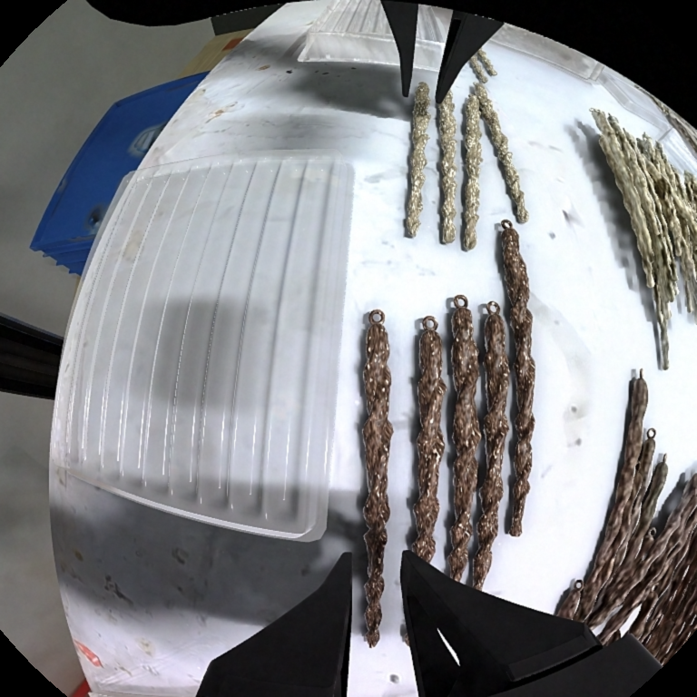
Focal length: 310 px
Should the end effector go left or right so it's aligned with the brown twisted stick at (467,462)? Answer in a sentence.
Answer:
Compared with the jaws, the brown twisted stick at (467,462) is off to the right.
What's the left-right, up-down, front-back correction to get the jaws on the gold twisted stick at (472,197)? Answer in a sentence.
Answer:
The displacement from the fingertips to the gold twisted stick at (472,197) in the end-effector frame is 56 mm right, 159 mm up and 53 mm forward.
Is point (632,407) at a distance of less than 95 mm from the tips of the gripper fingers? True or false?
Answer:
false
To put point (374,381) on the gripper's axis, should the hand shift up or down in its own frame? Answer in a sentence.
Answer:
To aim directly at point (374,381), the end effector must shift, in its own frame, up.
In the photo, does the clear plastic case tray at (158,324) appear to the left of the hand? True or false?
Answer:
true
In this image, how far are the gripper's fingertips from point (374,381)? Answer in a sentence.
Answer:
Measured from the fingertips, point (374,381) is 71 mm away.
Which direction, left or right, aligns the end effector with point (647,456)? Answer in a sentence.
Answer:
Horizontally, point (647,456) is offset from the gripper to the right.
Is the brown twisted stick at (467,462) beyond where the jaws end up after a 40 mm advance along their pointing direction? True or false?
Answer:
false
